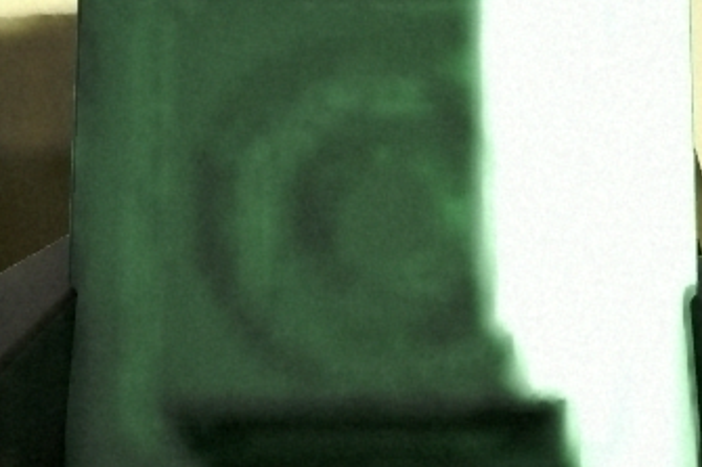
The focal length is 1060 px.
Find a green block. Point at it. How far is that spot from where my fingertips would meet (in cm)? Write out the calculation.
Where the fingertips would meet: pixel (341, 278), depth ≈ 11.1 cm
Green block: pixel (409, 176), depth ≈ 9.0 cm
Ahead = object depth - fingertip depth = 9.0 - 11.1 = -2.1 cm
Right of the fingertips ≈ 0.4 cm
Down from the fingertips ≈ -1.0 cm
Distance = √(ahead² + right² + down²) = √((-2.1)² + 0.4² + (-1.0)²) = 2.4 cm
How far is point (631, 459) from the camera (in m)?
0.086
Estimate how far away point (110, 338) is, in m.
0.089
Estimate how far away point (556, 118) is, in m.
0.091
